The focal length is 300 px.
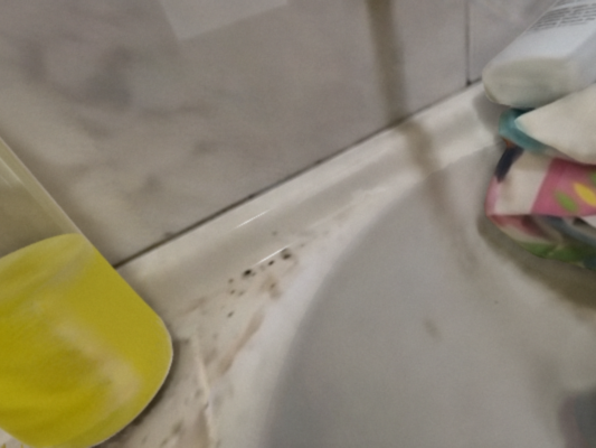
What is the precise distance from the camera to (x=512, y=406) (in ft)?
0.661

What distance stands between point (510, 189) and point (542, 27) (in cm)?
11.0

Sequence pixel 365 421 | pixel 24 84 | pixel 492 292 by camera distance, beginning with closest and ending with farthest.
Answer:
pixel 24 84 → pixel 365 421 → pixel 492 292

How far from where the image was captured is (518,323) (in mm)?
227

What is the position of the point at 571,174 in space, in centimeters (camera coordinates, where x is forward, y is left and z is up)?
(17.0, -16.7, 3.0)

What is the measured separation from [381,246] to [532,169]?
0.373 feet

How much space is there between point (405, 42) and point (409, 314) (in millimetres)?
186

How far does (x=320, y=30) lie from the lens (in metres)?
0.172

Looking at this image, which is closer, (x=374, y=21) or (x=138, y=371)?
(x=138, y=371)

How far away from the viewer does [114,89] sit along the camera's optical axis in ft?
0.481

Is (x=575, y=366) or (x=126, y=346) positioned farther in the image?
(x=575, y=366)

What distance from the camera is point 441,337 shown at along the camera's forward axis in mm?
214

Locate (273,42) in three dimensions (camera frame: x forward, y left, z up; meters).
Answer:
(0.165, 0.013, 0.100)

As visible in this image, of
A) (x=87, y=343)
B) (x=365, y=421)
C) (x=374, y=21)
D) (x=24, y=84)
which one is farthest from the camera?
(x=374, y=21)

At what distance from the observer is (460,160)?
0.216 meters

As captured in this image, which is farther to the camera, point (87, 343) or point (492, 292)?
point (492, 292)

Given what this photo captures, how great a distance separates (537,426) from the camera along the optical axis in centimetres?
19.5

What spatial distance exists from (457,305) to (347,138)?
15.4 cm

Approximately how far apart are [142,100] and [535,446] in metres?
0.315

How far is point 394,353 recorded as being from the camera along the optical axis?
190 mm

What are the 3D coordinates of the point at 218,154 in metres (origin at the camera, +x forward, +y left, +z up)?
(0.176, 0.045, 0.040)

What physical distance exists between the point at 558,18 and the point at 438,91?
82mm

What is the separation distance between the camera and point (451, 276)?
0.741 feet
